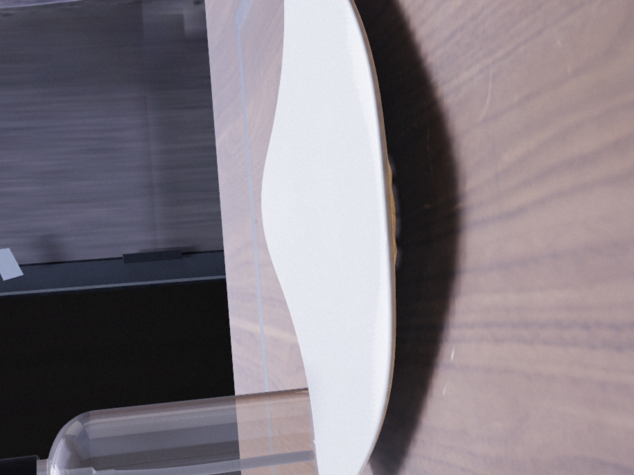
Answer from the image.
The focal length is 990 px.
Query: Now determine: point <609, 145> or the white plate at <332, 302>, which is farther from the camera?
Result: Of point <609, 145> and the white plate at <332, 302>, the more remote from the camera is the white plate at <332, 302>.
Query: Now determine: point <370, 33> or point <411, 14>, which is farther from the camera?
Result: Of point <370, 33> and point <411, 14>, the more remote from the camera is point <370, 33>.
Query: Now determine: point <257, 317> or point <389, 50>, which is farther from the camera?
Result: Of point <257, 317> and point <389, 50>, the more remote from the camera is point <257, 317>.
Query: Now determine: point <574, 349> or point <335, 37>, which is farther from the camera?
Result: Of point <574, 349> and point <335, 37>, the more remote from the camera is point <335, 37>.
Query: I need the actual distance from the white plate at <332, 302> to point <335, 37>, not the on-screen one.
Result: The real-world distance between the white plate at <332, 302> and point <335, 37> is approximately 13.3 centimetres.
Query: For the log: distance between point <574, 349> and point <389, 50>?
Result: The 3D distance between point <574, 349> and point <389, 50> comes to 17.2 centimetres.
